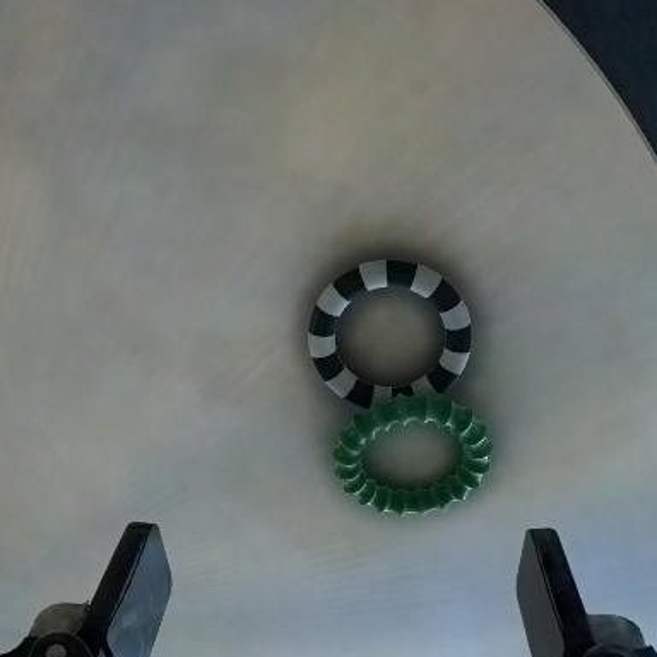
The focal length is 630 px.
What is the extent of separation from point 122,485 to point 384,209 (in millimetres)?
173

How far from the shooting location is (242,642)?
0.32m

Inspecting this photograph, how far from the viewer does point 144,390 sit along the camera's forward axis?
26.0cm

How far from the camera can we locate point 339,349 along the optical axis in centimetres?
24.5

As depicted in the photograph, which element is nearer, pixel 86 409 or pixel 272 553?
pixel 86 409

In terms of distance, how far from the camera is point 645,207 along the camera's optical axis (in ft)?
0.70

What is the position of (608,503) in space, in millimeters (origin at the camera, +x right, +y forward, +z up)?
(127, 265, -82)

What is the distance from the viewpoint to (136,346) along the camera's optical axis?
25.2cm

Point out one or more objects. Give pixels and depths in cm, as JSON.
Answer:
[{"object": "green ring", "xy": [401, 409], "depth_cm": 23.1}]

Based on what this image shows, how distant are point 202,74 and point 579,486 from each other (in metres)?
0.23

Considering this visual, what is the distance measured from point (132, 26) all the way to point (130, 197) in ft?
0.21

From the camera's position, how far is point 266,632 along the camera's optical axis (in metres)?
0.31

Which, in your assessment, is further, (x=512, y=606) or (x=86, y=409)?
(x=512, y=606)

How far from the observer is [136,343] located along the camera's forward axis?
0.825ft

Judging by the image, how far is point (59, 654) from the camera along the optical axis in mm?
98

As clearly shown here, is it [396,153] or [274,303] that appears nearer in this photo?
[396,153]

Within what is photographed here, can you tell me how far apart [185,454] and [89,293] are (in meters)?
0.08

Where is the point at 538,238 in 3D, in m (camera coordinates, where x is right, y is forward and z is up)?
(0.077, 0.222, 0.033)
